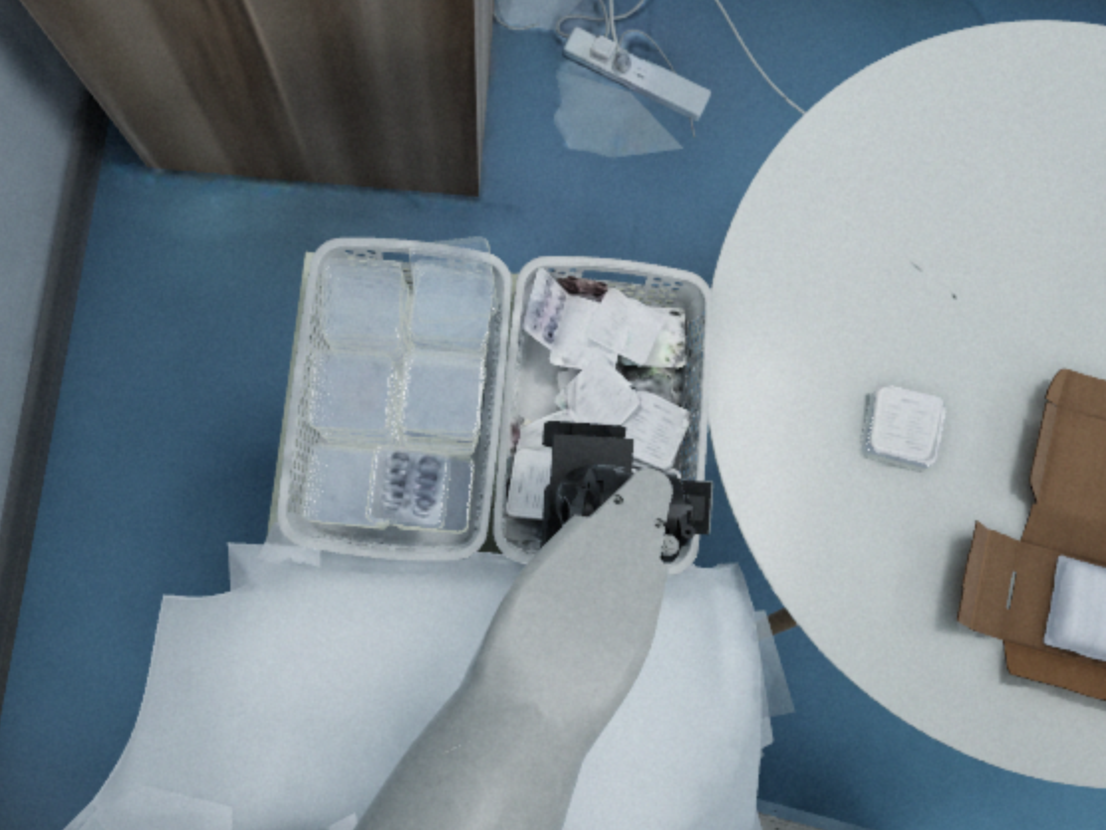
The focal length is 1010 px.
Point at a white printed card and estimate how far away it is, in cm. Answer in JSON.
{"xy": [914, 421], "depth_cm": 98.1}
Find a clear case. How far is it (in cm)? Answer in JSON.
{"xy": [348, 292], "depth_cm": 93.3}
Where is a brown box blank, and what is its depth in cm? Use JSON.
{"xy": [1085, 469], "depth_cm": 99.2}
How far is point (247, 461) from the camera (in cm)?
174.5
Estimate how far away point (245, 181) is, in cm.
182.5
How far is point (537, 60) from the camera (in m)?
1.903
